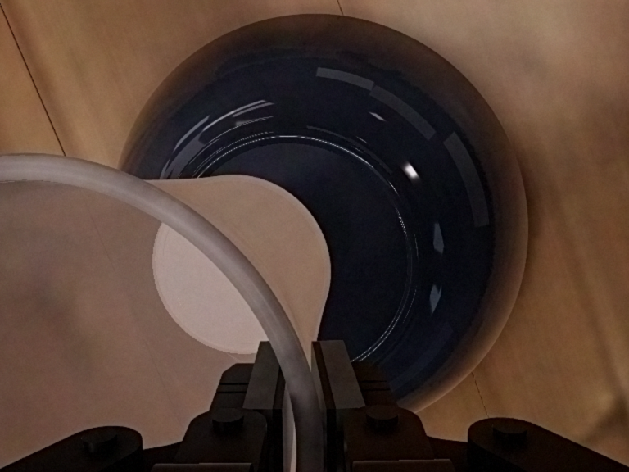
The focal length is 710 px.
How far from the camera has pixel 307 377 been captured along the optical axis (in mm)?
123

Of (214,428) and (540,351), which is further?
(540,351)

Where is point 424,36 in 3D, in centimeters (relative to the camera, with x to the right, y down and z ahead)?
(4.8, -8.8, 31.1)

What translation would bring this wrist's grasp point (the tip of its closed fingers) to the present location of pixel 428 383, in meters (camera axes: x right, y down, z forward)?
(0.051, 0.029, 0.153)

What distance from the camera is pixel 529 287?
32.7 centimetres

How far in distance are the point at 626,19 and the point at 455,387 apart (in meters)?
0.182

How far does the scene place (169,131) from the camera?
29.0cm

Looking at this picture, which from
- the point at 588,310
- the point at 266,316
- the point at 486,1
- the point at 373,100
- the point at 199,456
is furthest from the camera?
the point at 588,310

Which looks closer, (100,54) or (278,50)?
(278,50)

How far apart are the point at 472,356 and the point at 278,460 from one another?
0.205 m

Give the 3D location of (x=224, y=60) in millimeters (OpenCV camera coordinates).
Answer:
(-37, -73, 294)

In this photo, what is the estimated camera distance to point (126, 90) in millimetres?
338

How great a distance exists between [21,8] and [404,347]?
239mm

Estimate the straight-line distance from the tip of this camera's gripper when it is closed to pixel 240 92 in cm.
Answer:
16.3

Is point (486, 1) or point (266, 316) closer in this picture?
point (266, 316)

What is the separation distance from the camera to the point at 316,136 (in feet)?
0.889

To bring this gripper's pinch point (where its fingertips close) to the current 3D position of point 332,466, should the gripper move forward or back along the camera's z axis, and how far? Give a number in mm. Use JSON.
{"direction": "back", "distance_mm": 30}

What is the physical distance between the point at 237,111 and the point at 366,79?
5.2cm

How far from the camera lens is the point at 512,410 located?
0.341 metres

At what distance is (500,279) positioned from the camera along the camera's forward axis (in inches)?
11.65

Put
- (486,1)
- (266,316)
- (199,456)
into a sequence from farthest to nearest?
(486,1) → (266,316) → (199,456)

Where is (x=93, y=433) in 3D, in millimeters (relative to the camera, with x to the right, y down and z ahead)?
(-32, 29, 104)

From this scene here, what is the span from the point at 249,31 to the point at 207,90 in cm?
3.9

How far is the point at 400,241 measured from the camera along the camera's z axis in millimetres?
276

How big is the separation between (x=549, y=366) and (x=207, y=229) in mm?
257

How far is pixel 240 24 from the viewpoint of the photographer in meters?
0.323

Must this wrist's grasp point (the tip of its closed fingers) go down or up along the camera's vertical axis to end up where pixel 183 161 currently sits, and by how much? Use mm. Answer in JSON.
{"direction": "up", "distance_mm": 64}
